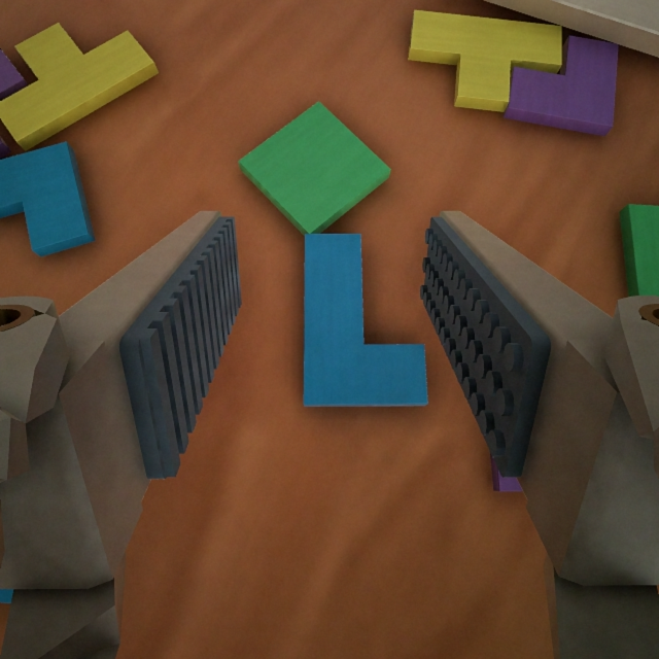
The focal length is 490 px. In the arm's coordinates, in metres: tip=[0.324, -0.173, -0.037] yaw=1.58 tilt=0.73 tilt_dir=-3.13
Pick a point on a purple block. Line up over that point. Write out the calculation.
Purple block: at (560, 104)
Going straight down, the gripper lands at: (329, 295)
Gap right in the picture ≈ 0.067 m
Gap up in the picture ≈ 0.058 m
Picture right, in the arm's axes = (cos(yaw), sin(yaw)) = (cos(1.58), sin(1.58)) = (-0.009, 1.000)
Picture up, in the arm's axes = (-sin(yaw), cos(yaw)) = (-1.000, -0.009)
Move = gap right × picture right + gap up × picture up = 0.067 × (-0.009, 1.000) + 0.058 × (-1.000, -0.009) = (-0.059, 0.066) m
New position = tip + move = (0.324, -0.173) + (-0.059, 0.066) = (0.265, -0.107) m
Distance to move = √((-0.059)² + 0.066²) = 0.089 m
Lined up already (within 0.02 m)? 0.089 ≥ 0.02, so no
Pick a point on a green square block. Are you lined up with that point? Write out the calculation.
Green square block: at (317, 165)
Going straight down, the gripper lands at: (329, 295)
Gap right in the picture ≈ -0.003 m
Gap up in the picture ≈ 0.038 m
Picture right, in the arm's axes = (cos(yaw), sin(yaw)) = (cos(1.58), sin(1.58)) = (-0.009, 1.000)
Picture up, in the arm's axes = (-sin(yaw), cos(yaw)) = (-1.000, -0.009)
Move = gap right × picture right + gap up × picture up = -0.003 × (-0.009, 1.000) + 0.038 × (-1.000, -0.009) = (-0.038, -0.003) m
New position = tip + move = (0.324, -0.173) + (-0.038, -0.003) = (0.286, -0.176) m
Distance to move = √((-0.038)² + (-0.003)²) = 0.038 m
Lined up (within 0.02 m)? 0.038 ≥ 0.02, so no
